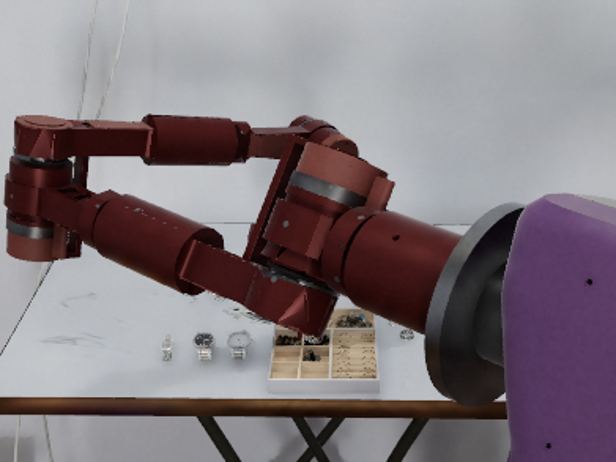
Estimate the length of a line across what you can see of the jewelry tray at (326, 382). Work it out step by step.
Real size ≈ 15.6 cm
Edges: (270, 350), (377, 350)
Apparent size = 377 − 270 = 107 px
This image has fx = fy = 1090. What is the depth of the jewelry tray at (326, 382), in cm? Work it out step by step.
Distance from the camera = focal length × real size ÷ apparent size = 1090 × 15.6 ÷ 107 = 158.9 cm
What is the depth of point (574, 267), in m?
0.772
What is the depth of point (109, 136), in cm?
124.1
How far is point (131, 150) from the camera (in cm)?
126.3
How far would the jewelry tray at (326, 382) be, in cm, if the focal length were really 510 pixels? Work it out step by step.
Distance from the camera = focal length × real size ÷ apparent size = 510 × 15.6 ÷ 107 = 74.4 cm
